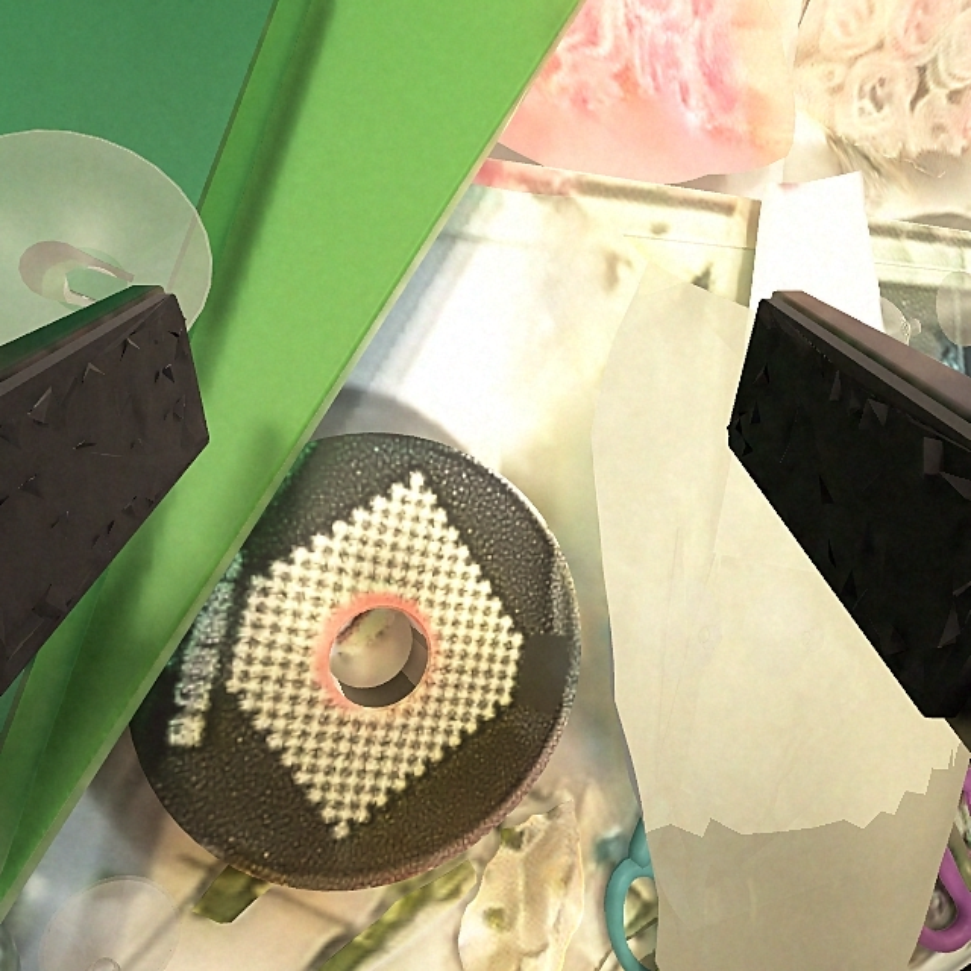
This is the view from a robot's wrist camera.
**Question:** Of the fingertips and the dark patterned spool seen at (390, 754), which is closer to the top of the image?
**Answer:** The fingertips.

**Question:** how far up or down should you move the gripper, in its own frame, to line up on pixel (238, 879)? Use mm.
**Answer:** 197 millimetres down.

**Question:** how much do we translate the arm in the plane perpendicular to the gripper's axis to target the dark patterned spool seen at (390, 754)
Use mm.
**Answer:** 30 millimetres left, then 156 millimetres down.

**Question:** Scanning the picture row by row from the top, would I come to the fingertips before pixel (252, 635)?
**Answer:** Yes.

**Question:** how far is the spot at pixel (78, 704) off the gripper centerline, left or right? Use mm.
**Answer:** 94 millimetres left.

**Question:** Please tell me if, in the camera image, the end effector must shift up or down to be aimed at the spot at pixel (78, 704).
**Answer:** Down.

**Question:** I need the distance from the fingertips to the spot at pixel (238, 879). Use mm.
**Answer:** 217 millimetres.

